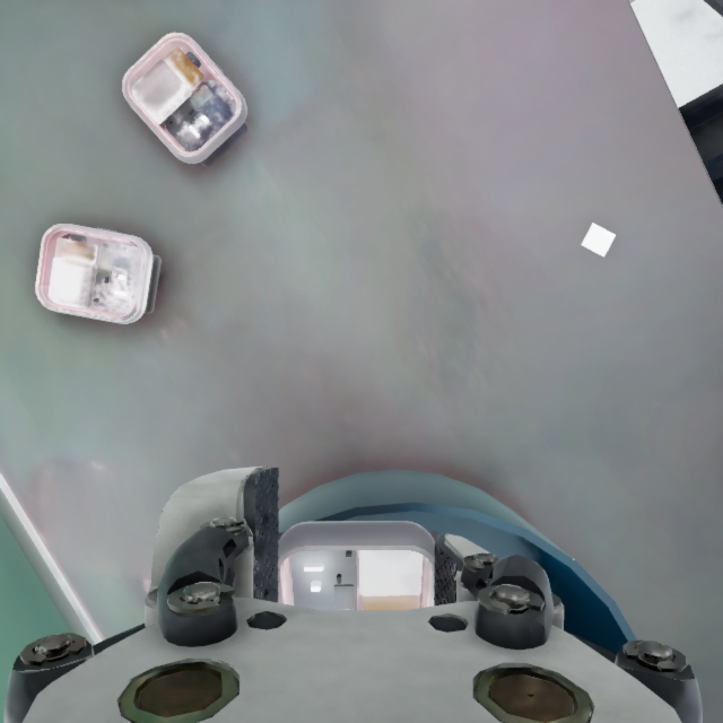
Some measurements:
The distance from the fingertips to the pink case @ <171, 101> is 8 inches.
